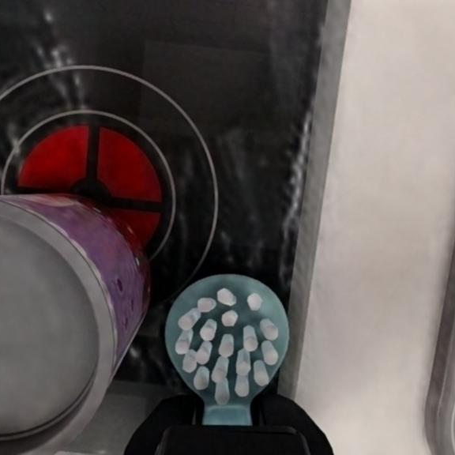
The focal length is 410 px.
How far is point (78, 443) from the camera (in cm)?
15.4
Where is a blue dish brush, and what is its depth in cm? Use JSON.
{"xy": [225, 339], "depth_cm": 12.6}
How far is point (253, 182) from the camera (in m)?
0.14
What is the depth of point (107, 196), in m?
0.14
